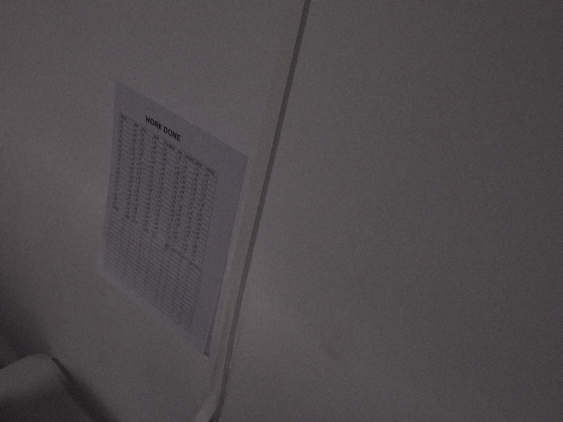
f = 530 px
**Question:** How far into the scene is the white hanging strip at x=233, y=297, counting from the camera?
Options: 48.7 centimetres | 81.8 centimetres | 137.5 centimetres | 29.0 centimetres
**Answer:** 81.8 centimetres

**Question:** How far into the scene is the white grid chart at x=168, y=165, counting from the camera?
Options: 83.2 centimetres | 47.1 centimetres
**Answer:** 83.2 centimetres

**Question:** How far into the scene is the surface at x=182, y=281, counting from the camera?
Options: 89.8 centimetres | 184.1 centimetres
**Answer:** 89.8 centimetres

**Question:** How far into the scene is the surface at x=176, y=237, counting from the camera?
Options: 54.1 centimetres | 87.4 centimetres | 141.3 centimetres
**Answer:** 87.4 centimetres

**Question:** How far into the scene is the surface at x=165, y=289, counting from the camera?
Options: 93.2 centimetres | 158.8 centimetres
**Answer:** 93.2 centimetres

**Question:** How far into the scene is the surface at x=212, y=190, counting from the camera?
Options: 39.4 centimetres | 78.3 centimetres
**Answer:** 78.3 centimetres

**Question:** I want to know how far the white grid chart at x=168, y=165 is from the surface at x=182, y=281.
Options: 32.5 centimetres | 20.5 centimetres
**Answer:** 20.5 centimetres

